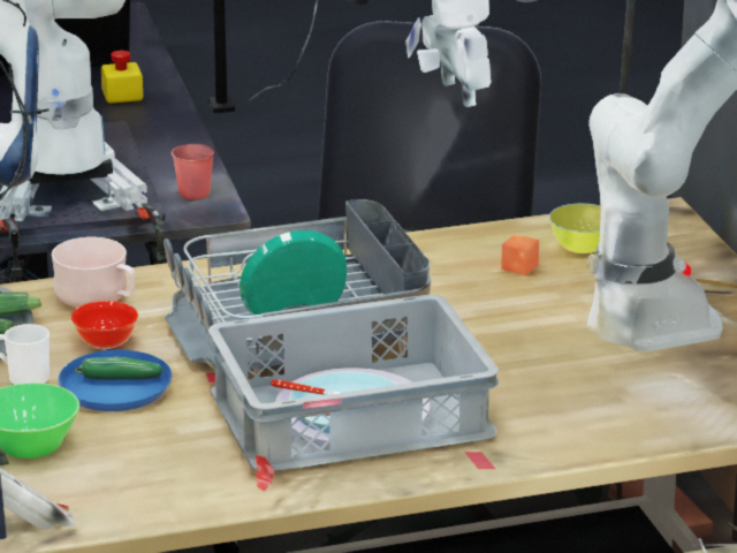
Prompt: Using depth, how far is the small red bowl at column 100, row 320 from the cutlery caddy at column 387, row 251 in feet?
Response: 1.6

Prompt: Compute the depth of the grey bin at column 324, row 338 in camera coordinates. In feet, please.
Response: 14.1

Prompt: Estimate the distance from the camera to the small red bowl at column 100, row 320. In feet, please.
Response: 14.6

Prompt: What depth does the camera see the bright green bowl at column 33, row 403 at in feet?
Response: 13.6

Prompt: Range to the green plate at column 293, row 267 in feet?
Response: 14.2

Prompt: How far from the camera would you say the green vegetable at column 106, row 365 is in feet?
Response: 14.1

Prompt: Give me the range from the camera to the cutlery caddy at column 387, row 251. In feet, please.
Response: 14.5

Prompt: For the log: distance between the bright green bowl at column 33, row 403 and the spot at pixel column 446, row 401 in feet?
Response: 2.1

